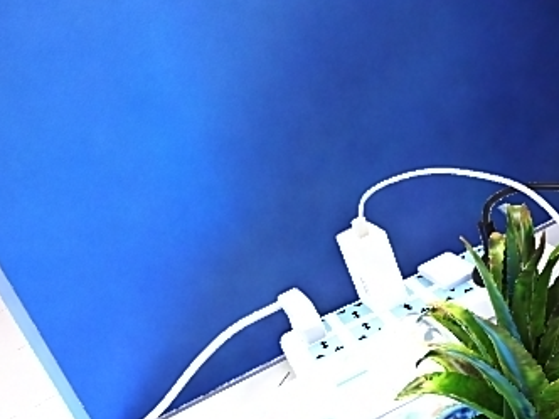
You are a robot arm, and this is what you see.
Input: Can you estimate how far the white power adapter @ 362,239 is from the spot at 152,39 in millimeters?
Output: 247 mm.
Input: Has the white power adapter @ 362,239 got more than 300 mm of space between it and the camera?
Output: Yes.
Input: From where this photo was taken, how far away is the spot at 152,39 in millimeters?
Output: 624 mm.
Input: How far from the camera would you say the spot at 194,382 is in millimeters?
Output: 706 mm.
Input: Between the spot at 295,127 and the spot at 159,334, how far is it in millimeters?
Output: 226 mm.
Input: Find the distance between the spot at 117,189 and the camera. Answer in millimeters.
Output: 640 mm.
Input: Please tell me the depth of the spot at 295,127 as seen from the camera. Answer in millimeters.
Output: 681 mm.
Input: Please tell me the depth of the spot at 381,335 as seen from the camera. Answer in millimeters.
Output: 618 mm.
